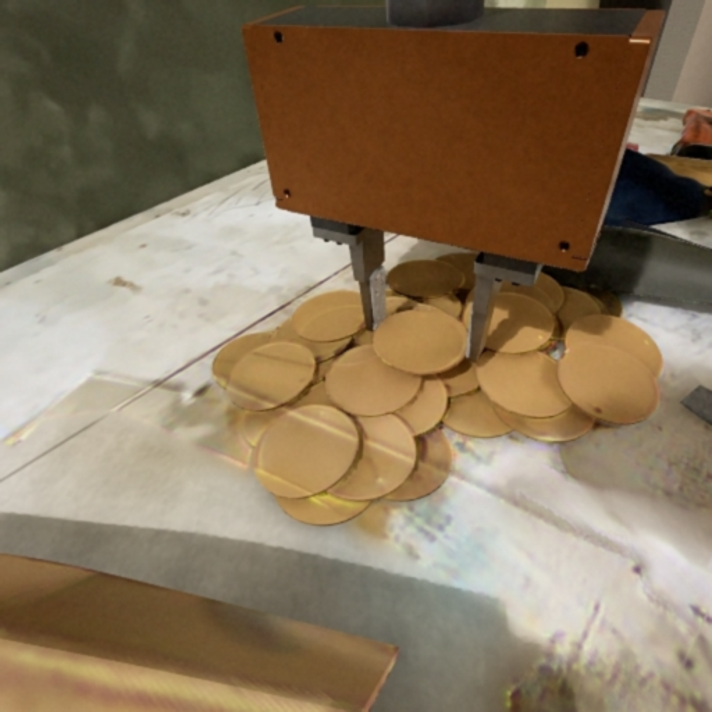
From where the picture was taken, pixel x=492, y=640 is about 20.0 cm away.
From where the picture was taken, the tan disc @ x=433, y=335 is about 29.8 cm away.
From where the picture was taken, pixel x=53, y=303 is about 39.5 cm away.
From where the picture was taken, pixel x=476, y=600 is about 21.1 cm away.
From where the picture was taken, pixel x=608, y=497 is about 24.2 cm away.
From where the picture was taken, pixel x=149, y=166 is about 51.0 cm away.
